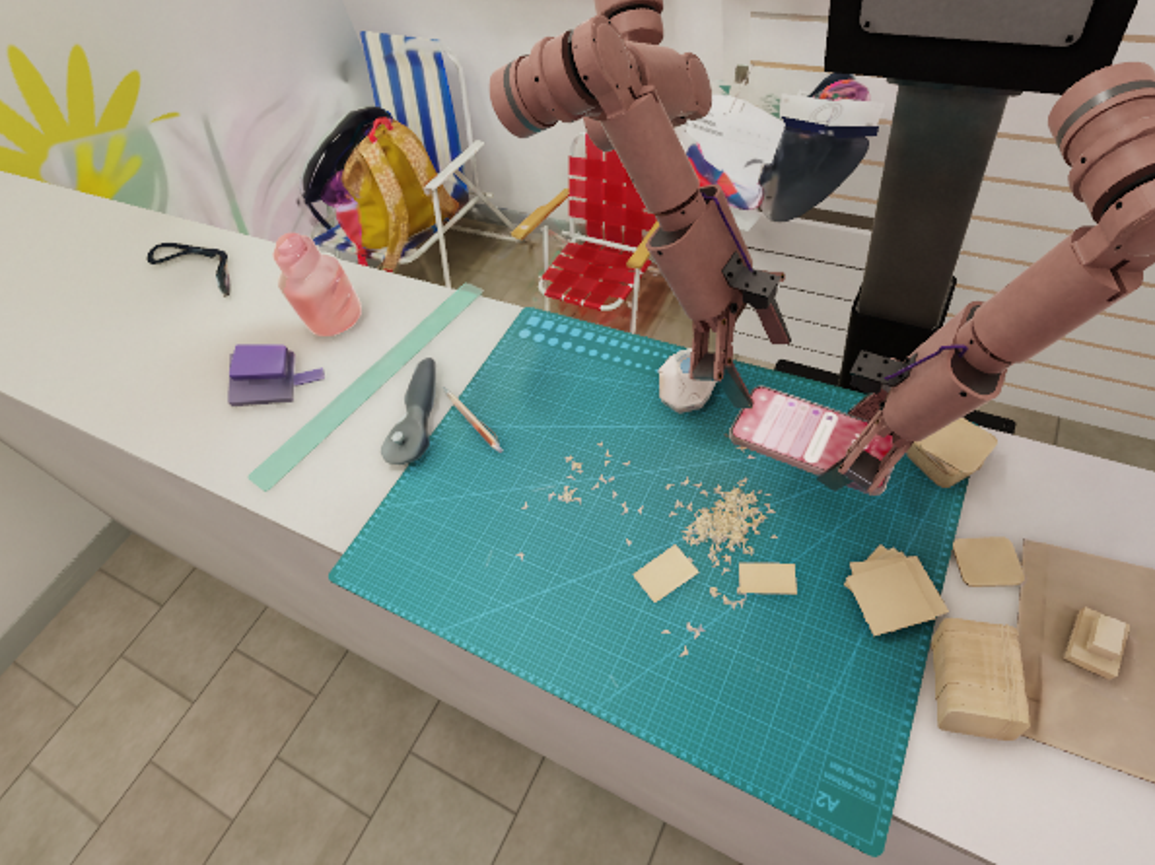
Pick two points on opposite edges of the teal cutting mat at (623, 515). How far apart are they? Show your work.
True span ≈ 60.4 cm
Edge pixels: (439, 422), (925, 669)
Apparent span = √((925 - 439)² + (669 - 422)²) = 545 px
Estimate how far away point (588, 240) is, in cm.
242.5
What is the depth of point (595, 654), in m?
0.697
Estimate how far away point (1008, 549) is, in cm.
69.8
